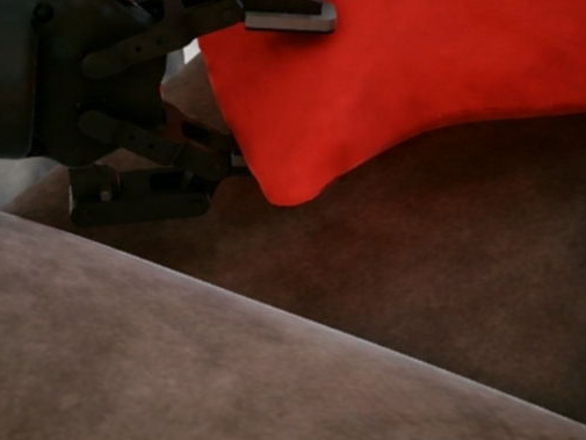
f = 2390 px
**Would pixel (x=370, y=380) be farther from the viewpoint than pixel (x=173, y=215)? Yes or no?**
no

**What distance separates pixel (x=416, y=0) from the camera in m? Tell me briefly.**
The depth is 0.993m.

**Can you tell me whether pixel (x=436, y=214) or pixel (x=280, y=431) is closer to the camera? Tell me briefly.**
Pixel (x=280, y=431), it seems.

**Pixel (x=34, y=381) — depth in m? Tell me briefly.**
Approximately 0.822m.

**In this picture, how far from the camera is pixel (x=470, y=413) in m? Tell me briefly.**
It's about 0.836m away.

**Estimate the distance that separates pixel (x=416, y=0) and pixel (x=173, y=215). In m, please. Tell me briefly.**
It's about 0.137m.

